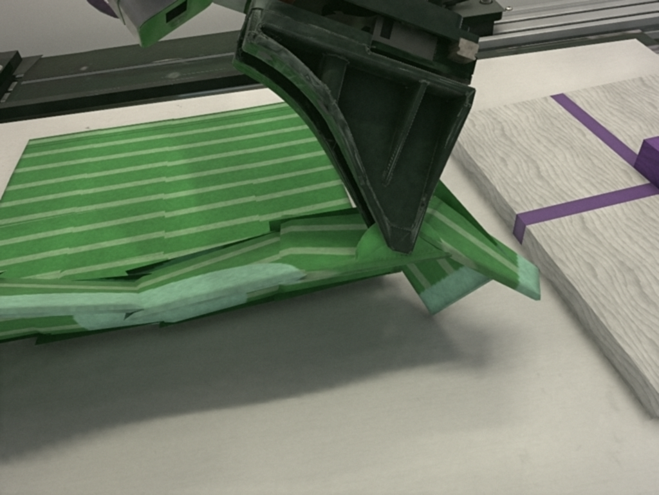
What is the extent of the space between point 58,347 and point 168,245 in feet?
0.357

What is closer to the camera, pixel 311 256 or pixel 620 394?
pixel 311 256

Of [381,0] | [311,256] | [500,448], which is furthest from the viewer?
[500,448]

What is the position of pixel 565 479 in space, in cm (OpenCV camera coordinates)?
(12.2, 12.0, 27.5)

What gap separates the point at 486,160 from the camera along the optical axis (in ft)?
1.458

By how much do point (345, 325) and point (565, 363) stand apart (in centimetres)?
13.9

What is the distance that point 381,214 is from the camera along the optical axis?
249 mm

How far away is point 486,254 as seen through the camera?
0.280 meters

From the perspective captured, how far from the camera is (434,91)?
24.1 centimetres

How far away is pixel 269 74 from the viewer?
25.0 centimetres

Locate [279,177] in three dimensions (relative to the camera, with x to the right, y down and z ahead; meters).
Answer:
(-0.045, -0.063, 0.479)

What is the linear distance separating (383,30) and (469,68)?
4.2cm

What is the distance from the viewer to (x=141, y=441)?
311 millimetres

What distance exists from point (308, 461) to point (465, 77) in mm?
214

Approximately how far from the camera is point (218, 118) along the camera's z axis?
565 millimetres

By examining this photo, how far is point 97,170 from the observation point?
0.513 m

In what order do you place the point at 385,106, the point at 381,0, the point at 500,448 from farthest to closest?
the point at 500,448 > the point at 385,106 > the point at 381,0

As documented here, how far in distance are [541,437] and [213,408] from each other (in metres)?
0.189

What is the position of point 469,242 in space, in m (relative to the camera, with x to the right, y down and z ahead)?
(0.074, -0.003, 0.283)

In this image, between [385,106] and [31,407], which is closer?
[385,106]

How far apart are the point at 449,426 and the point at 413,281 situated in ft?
0.319

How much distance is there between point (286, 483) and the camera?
0.940 ft

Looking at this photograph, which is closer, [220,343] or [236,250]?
[236,250]
